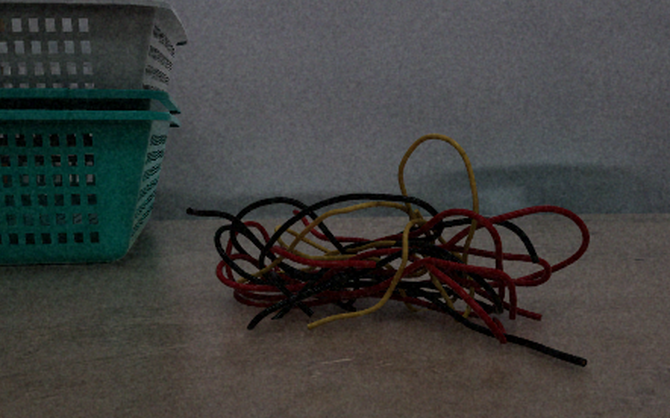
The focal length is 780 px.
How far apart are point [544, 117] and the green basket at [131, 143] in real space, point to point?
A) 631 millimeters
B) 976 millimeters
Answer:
A
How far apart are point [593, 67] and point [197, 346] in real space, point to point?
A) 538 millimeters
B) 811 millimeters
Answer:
B
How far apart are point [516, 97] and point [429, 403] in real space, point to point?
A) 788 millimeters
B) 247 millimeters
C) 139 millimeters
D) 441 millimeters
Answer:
A
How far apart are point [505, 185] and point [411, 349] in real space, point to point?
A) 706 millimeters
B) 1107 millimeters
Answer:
A
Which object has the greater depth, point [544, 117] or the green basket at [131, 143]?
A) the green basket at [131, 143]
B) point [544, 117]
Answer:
B
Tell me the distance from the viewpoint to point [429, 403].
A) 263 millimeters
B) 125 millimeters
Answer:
A
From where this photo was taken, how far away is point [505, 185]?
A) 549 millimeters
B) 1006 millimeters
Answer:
B
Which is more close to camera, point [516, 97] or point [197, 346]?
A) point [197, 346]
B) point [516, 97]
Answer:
A
